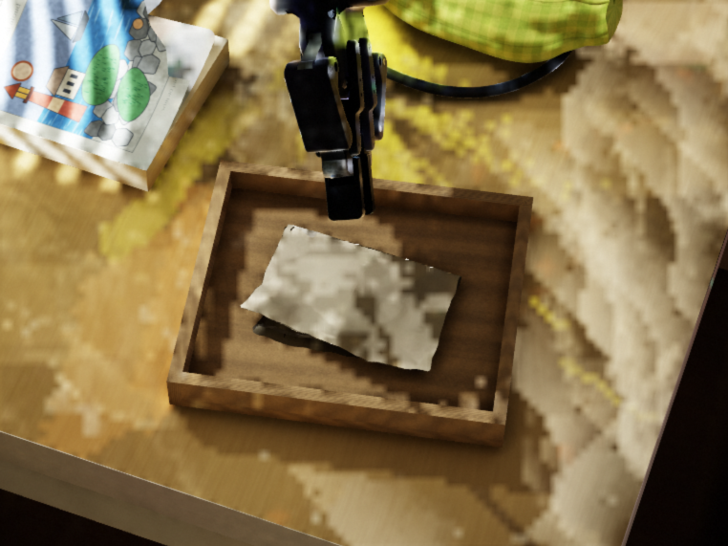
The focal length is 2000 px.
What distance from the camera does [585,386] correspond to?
3.955 ft

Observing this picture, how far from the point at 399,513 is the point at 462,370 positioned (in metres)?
0.101

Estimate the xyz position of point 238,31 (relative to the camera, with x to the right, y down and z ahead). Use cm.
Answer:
(-8.6, -16.6, 137.5)

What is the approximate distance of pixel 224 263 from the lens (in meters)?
1.248

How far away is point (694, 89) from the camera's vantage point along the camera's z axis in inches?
53.01

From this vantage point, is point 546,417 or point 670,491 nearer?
point 546,417

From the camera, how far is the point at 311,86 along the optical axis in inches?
45.61

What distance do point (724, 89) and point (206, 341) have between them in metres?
0.399

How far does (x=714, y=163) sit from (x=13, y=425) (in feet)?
1.580

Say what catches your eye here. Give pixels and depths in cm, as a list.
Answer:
- thin rectangular sheet (374, 301): 121.1 cm
- black cable (426, 86): 133.5 cm
- wooden tray (369, 407): 116.6 cm

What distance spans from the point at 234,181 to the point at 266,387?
165 millimetres

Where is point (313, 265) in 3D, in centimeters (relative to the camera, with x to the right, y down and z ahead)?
(-3.1, -0.5, 123.3)

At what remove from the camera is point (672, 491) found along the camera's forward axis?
2.016m

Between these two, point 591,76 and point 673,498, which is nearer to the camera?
point 591,76

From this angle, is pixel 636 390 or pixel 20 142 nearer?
pixel 636 390

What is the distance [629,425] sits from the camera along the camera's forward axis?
1.189 metres

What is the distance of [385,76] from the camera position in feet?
4.164

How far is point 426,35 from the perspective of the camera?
137.3cm
